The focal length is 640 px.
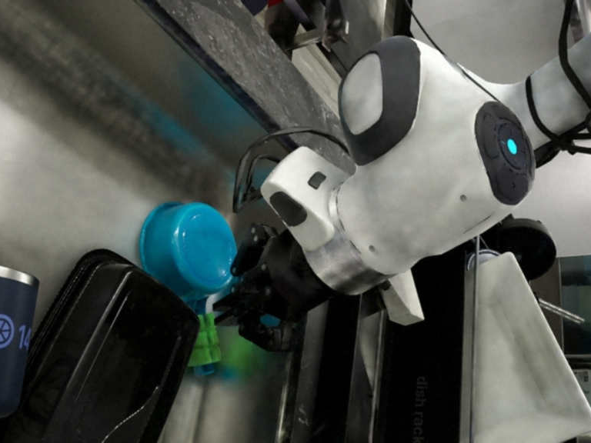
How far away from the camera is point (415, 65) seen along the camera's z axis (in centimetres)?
47.0

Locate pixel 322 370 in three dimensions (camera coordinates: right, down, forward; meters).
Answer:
(0.029, 0.157, 0.672)

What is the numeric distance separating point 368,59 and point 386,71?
3.3 centimetres

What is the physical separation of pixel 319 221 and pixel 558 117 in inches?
8.04

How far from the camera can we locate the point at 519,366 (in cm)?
58.9

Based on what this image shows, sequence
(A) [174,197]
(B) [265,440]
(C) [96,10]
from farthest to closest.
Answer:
1. (A) [174,197]
2. (B) [265,440]
3. (C) [96,10]

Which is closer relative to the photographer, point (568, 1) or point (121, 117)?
point (568, 1)

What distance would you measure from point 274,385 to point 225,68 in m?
0.322

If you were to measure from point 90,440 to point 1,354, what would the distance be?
13.0cm

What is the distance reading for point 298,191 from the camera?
1.642 ft

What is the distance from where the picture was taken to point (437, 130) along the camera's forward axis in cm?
43.4

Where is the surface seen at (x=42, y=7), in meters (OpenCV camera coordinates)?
(-0.221, -0.188, 0.563)

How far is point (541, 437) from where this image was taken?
1.779 ft

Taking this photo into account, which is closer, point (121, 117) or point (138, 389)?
point (138, 389)

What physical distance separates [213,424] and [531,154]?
0.435 m

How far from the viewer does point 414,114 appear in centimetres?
45.4

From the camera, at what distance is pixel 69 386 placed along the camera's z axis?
0.517 meters

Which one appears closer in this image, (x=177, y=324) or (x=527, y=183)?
(x=527, y=183)

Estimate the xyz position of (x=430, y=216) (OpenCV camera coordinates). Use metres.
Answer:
(0.093, -0.003, 0.436)

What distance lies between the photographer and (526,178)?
0.430 meters

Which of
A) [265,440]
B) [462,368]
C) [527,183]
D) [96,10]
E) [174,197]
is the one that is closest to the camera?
[527,183]

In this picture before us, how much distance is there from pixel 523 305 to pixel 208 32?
38.7 centimetres

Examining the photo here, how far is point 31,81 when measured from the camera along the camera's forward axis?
581mm
